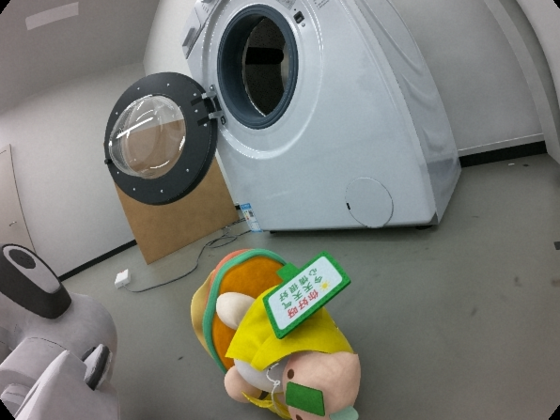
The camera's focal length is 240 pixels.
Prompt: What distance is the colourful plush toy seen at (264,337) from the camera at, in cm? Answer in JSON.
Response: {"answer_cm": 14}

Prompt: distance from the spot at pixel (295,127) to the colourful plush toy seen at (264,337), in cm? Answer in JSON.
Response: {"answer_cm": 44}

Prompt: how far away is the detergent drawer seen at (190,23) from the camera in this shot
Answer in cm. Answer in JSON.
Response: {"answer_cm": 58}

